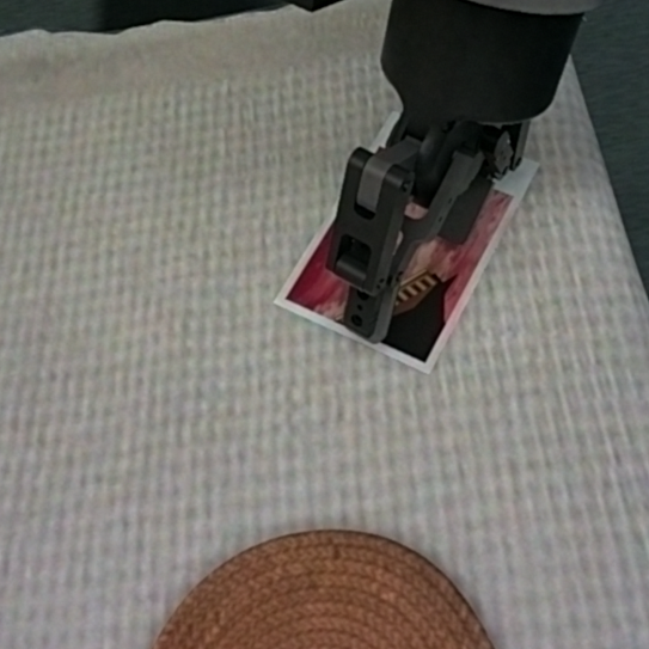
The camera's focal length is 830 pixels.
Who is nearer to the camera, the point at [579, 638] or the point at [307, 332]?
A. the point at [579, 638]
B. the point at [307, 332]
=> A
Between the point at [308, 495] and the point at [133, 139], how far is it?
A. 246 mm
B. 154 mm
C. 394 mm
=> A
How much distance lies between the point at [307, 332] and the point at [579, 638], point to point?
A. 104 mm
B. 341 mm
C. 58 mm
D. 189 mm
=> D
